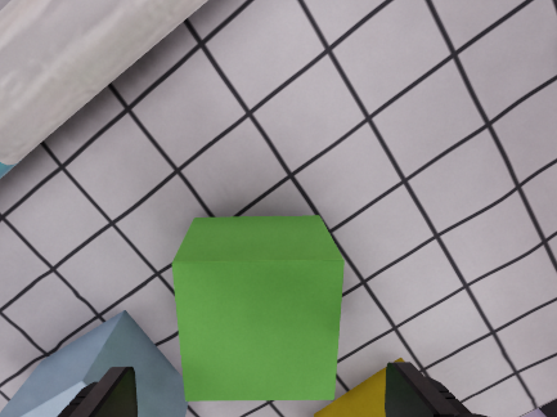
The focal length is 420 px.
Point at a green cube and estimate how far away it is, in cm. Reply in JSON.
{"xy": [277, 321], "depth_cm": 18.0}
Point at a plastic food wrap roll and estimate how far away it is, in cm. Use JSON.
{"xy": [4, 104], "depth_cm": 17.1}
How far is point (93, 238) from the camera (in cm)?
23.9
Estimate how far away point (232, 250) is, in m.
0.182
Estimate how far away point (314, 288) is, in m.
0.174
